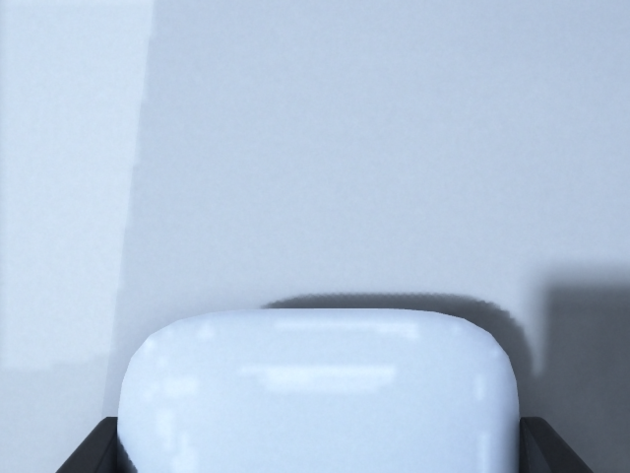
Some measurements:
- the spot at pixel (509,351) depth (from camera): 14.8 cm
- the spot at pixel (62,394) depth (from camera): 14.5 cm
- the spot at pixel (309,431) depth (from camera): 9.9 cm
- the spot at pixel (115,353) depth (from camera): 14.2 cm
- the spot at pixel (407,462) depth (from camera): 10.1 cm
